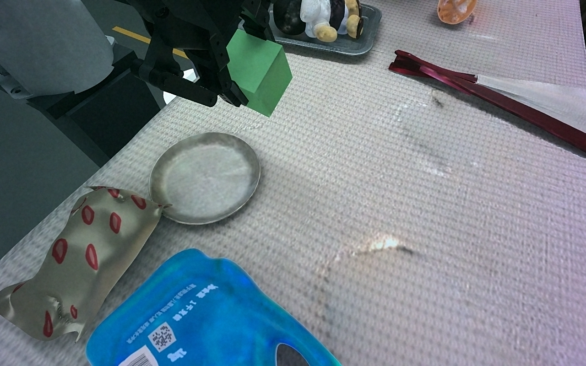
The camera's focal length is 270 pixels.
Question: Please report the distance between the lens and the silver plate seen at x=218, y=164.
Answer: 14.2 inches.

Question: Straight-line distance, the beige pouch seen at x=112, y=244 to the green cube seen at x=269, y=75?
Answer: 8.5 inches.

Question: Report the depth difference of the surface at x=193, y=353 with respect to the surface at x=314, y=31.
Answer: -11.5 inches.

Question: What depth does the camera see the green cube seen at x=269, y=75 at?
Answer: 9.4 inches.

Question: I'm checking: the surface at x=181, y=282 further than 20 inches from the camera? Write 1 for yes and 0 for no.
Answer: 0

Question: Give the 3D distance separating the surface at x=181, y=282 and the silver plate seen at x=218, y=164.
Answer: 7.1 inches.

